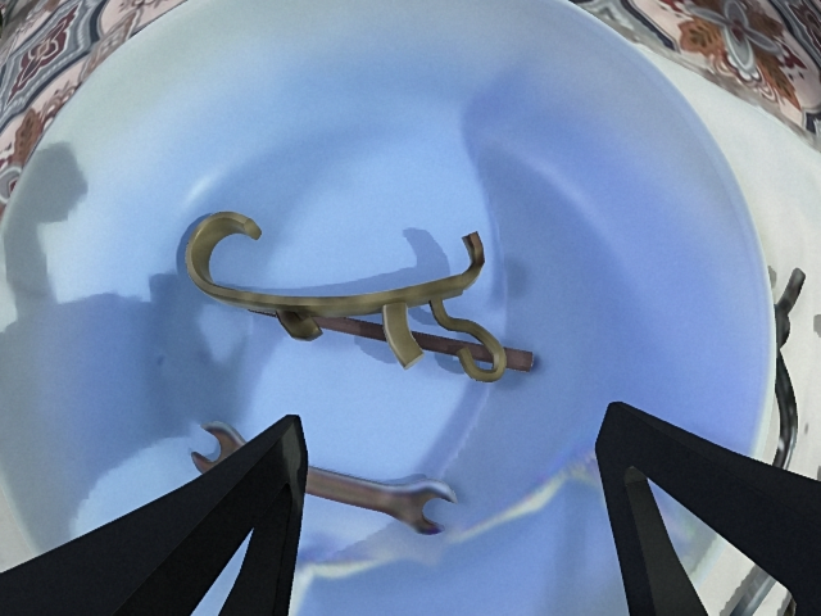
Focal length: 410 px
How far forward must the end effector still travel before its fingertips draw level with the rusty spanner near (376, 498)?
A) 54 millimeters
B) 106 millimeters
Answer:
A)
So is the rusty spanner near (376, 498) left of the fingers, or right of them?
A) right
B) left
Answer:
B)
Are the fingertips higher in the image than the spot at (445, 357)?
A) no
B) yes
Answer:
A)
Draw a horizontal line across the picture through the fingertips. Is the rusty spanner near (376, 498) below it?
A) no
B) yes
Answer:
B)
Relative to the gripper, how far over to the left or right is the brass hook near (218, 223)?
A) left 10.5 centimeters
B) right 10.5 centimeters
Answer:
A)
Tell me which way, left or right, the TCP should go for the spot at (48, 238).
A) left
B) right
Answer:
A)
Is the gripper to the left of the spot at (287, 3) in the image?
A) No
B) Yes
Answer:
A)
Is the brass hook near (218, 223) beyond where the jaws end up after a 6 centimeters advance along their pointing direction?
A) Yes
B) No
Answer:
A)
